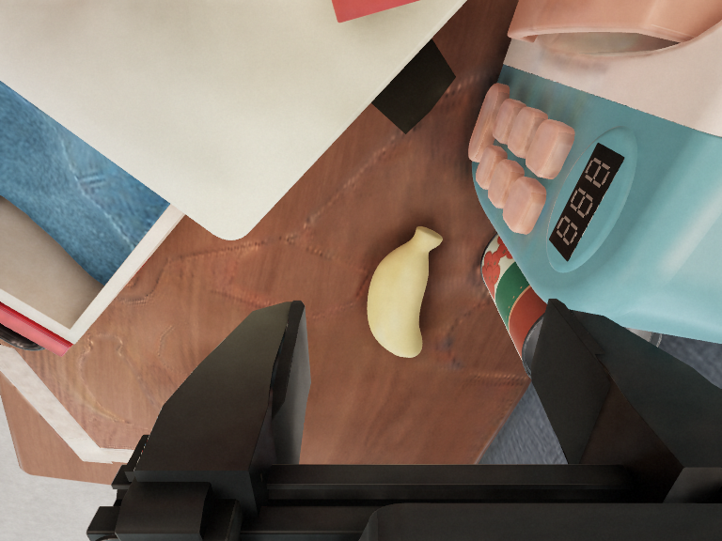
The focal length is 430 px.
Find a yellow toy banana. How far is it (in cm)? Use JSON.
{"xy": [399, 330], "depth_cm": 26.7}
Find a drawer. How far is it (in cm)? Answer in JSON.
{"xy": [51, 314], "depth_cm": 19.1}
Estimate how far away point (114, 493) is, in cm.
152.8
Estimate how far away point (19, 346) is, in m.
0.245
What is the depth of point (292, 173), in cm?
13.9
